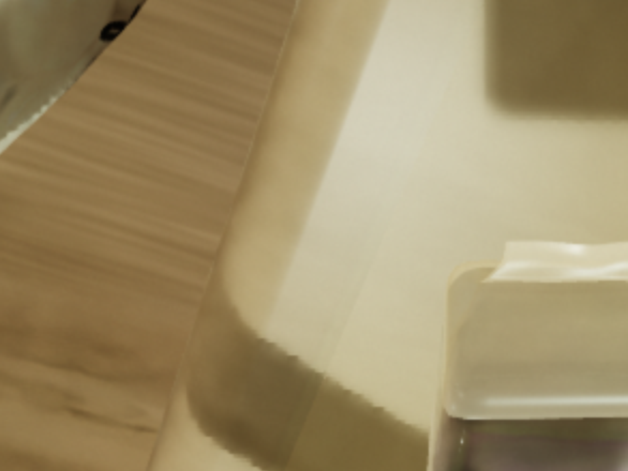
<question>Find the distance between the spot at [339, 332] and the camera.</question>
<answer>Close to 275 millimetres.</answer>
<question>Need depth of the spot at [307, 369] from the camera.</question>
<answer>Roughly 282 millimetres.</answer>
<question>I'd like the distance from the camera to the spot at [341, 454].</question>
<answer>Depth: 296 millimetres.</answer>
<question>Depth to the spot at [408, 178], please.</question>
<answer>Looks like 250 millimetres.</answer>
<question>Depth order question: does the spot at [121, 457] come after the spot at [65, 215] going away from the camera? Yes or no?</question>
<answer>Yes</answer>
<question>Check: the spot at [517, 225] nearer than 370 millimetres to camera? Yes or no?</question>
<answer>Yes</answer>
<question>What is the true 3D distance from the spot at [307, 369] to the spot at [341, 454]?</question>
<answer>Best guess: 27 millimetres.</answer>
